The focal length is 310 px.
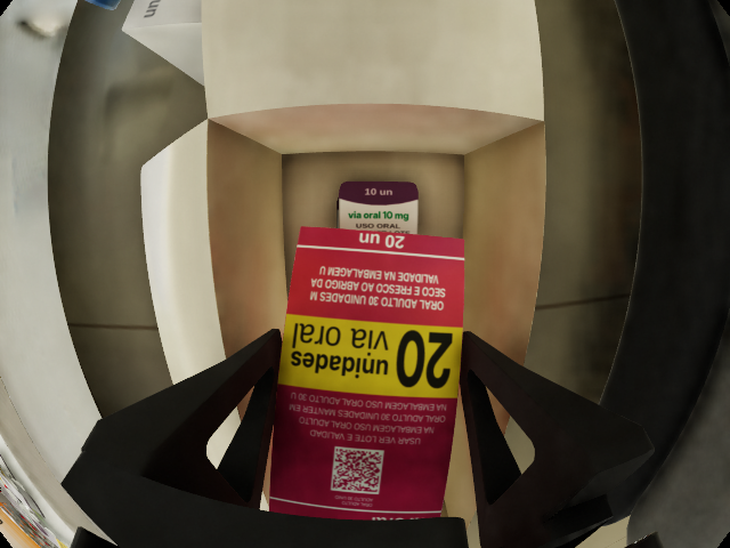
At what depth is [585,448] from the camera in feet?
0.127

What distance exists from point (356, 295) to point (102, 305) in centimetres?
22.9

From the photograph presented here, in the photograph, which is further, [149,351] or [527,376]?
[149,351]

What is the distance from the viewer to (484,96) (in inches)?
2.93

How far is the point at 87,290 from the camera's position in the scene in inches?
7.34

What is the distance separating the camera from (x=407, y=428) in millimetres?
99

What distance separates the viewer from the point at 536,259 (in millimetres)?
90

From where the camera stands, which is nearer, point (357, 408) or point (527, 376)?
point (527, 376)

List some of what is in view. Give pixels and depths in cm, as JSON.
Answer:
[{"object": "magenta medicine box", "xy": [346, 296], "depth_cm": 11.2}]

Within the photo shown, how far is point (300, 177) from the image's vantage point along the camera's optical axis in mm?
166

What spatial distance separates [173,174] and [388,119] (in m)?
0.085

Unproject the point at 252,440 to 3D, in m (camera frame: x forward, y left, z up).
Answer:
(0.086, 0.037, -0.055)

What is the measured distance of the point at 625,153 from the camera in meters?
0.156

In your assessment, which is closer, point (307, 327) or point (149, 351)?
point (307, 327)

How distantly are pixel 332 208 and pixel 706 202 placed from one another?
0.648 feet

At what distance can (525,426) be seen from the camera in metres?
0.060

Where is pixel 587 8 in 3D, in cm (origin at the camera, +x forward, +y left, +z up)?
(12.8, -17.3, 20.6)

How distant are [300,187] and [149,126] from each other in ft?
0.403
